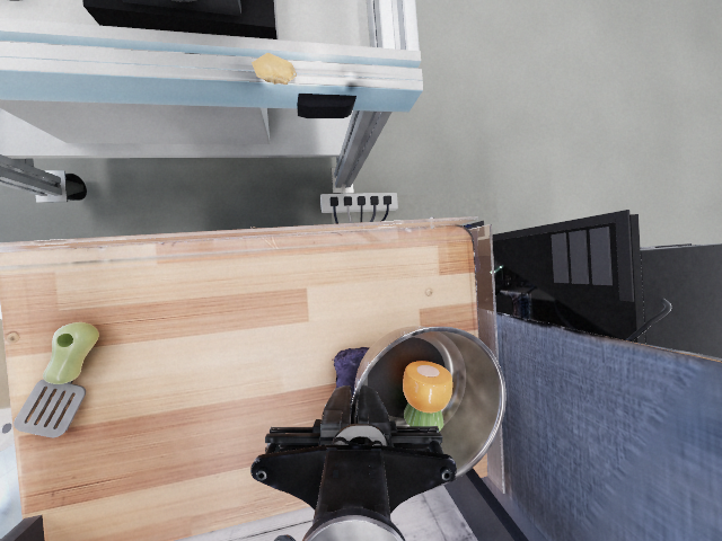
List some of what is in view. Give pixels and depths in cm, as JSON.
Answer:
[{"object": "spatula", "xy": [62, 362], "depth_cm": 19.2}, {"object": "orange vegetable", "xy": [426, 378], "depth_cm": 20.2}]

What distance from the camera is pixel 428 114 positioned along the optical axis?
0.83 m

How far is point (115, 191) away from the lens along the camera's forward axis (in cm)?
66.2

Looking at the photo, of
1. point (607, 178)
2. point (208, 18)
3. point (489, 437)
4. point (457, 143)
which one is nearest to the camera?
point (489, 437)

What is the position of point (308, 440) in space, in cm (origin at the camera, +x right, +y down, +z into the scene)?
(-2.9, 9.5, 15.0)

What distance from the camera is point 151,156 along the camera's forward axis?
0.51 m

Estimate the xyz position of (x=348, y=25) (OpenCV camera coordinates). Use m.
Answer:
(-0.014, -0.271, 0.297)

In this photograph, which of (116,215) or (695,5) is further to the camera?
(695,5)

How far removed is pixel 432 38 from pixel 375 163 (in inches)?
17.29

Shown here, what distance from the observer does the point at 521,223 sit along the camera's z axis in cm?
89.6

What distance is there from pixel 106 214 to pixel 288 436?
805 millimetres

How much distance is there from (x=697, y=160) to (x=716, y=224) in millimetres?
271

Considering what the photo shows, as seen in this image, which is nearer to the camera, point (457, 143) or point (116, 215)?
point (116, 215)

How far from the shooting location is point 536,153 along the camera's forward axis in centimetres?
90.7

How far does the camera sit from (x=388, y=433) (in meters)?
0.15

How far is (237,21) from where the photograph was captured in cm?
22.6

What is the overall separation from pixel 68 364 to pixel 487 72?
1.16m

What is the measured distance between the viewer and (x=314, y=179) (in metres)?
0.76
